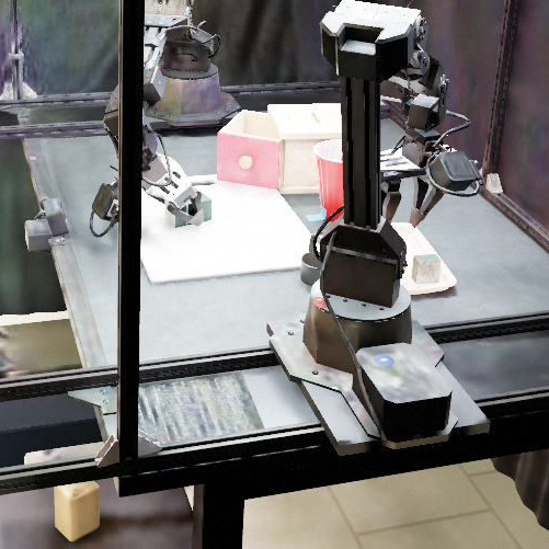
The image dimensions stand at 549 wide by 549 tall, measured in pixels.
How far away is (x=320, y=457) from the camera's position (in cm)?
126.3

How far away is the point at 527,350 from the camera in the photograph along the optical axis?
4.804ft

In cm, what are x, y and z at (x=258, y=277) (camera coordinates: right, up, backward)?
(-2.4, -0.4, -160.4)

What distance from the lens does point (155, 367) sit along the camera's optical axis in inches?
52.95

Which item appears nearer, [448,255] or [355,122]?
[355,122]

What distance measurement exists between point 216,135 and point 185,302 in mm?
663

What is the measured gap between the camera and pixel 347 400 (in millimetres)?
1276

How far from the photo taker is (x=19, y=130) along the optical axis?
6.682 ft

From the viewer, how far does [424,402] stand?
1.21 metres

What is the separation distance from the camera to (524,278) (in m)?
1.64

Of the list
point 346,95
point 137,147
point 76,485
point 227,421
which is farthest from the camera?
point 76,485

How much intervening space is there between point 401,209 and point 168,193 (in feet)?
1.39

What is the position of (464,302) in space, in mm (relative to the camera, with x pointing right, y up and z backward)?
(272, -40, -1568)

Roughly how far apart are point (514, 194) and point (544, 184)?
104 mm

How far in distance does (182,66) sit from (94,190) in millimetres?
394

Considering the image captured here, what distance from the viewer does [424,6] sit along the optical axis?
2095 mm

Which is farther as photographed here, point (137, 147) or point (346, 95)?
point (346, 95)
